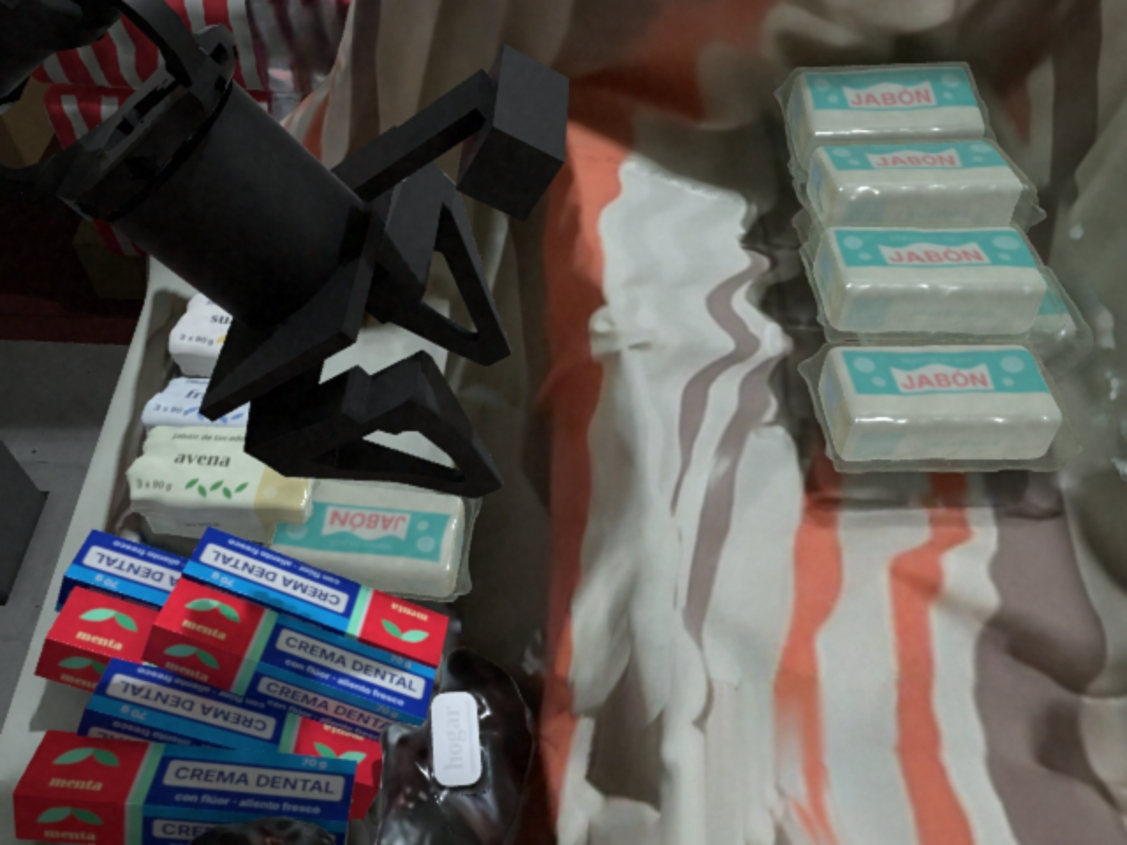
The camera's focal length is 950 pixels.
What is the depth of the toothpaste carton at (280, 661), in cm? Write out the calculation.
Real size ≈ 14.1 cm
Opposite edges: (157, 617), (425, 714)
Size in the image = sqrt((425 - 157)^2 + (714 - 617)^2) = 285 px
Depth = focal length * real size / size in the image = 950 * 14.1 / 285 = 47.0 cm
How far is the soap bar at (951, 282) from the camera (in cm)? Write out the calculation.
Real size ≈ 11.5 cm
Opposite edges: (808, 282), (1052, 282)
Size in the image = 1052 - 808 = 244 px
Depth = focal length * real size / size in the image = 950 * 11.5 / 244 = 44.8 cm
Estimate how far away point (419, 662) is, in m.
0.514
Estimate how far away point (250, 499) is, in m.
0.526
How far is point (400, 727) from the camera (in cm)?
46.4
